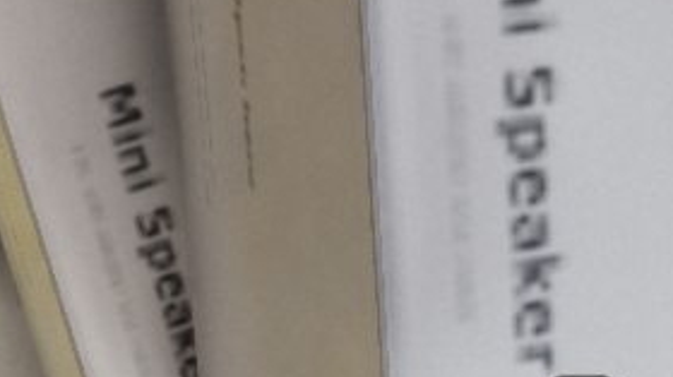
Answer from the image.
The surface at (143,250) or the surface at (335,294), which one's closer? The surface at (335,294), by the look of it.
Calculate the distance from the surface at (126,289) to the surface at (580,63). Report lengths in cm. Round it. Close to 10 centimeters.
Estimate how far from the lens the surface at (318,169) is. Report lengths in cm. Round it. About 18 centimeters.
How far into the scene is the surface at (265,265), counting from the camera, in cm? Round it. It's 21 centimeters away.
farther from camera: the surface at (126,289) than the surface at (580,63)? Write 1 for yes and 0 for no. 1
